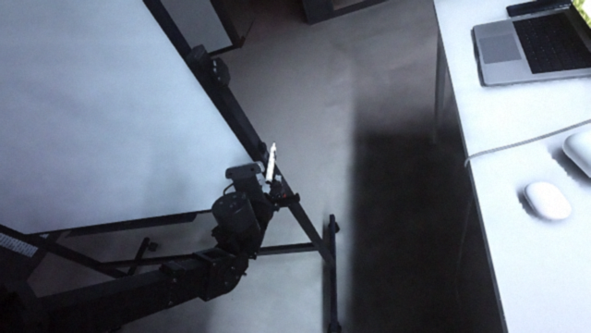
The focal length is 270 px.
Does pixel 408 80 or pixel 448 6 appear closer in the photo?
pixel 448 6

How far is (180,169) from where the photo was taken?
0.716 m

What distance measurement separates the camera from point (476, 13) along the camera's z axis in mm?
927

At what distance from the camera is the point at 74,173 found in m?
0.761

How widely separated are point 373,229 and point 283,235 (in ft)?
1.628

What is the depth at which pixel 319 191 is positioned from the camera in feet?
5.290

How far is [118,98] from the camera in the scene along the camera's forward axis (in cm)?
54.3

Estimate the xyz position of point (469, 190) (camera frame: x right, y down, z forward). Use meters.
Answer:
(0.859, 0.116, 1.308)

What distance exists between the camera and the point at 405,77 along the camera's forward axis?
2.046m

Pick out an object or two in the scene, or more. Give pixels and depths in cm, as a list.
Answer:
- mouse [545, 197]: 45.4 cm
- marker pen [268, 178]: 62.0 cm

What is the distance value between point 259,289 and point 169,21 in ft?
4.106

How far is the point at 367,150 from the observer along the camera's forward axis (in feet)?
5.573

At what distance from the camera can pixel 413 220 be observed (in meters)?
1.304

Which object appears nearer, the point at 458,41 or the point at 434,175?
the point at 458,41

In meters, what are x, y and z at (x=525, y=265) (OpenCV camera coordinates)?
(0.366, 0.158, 0.421)

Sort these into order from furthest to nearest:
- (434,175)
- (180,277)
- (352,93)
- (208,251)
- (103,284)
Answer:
(352,93) > (434,175) > (208,251) > (180,277) > (103,284)

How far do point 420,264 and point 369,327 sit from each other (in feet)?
1.142

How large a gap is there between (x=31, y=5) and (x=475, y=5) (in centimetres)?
124.6
